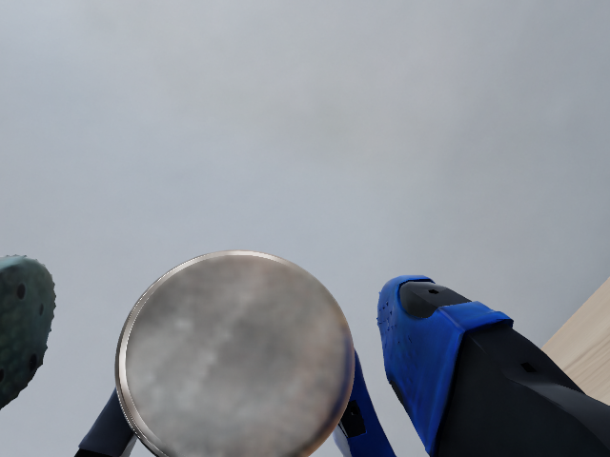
(1) In this image, is the point at (50,32) over 50 cm away from the camera? Reply YES or NO.
Solution: YES
(2) Is the point at (36,294) more remote from the camera than the point at (13,420)? Reply YES or NO.
Solution: NO
(3) What is the depth value of the point at (485,4) (cm)?
Solution: about 90.4 cm
(4) distance the point at (50,32) and the point at (13,420)
Report lengths in cm.
Solution: about 68.6 cm
(5) For this image, determine the depth of the point at (77,394). Report lengths in cm.
Solution: about 92.7 cm
(6) Let me know the depth of the point at (354,247). Report lengths in cm.
Solution: about 89.3 cm
